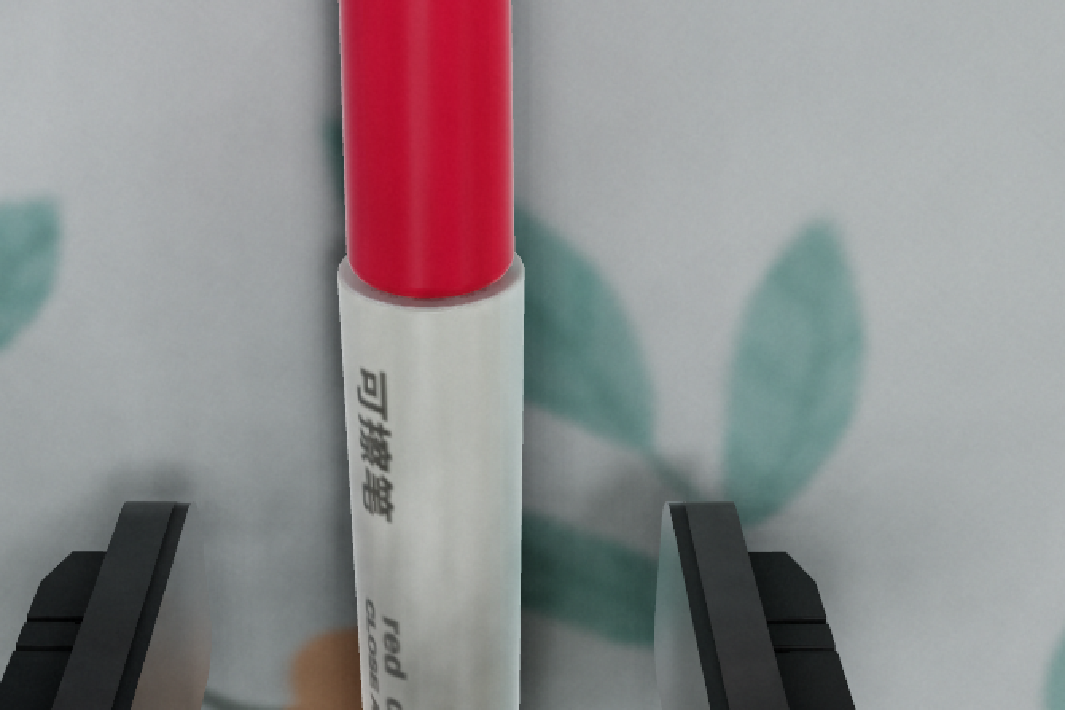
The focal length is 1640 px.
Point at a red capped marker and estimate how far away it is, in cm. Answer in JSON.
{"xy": [422, 467], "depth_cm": 15.5}
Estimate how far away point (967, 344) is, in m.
0.169
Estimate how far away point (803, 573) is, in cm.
16.0
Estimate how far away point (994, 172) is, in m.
0.160
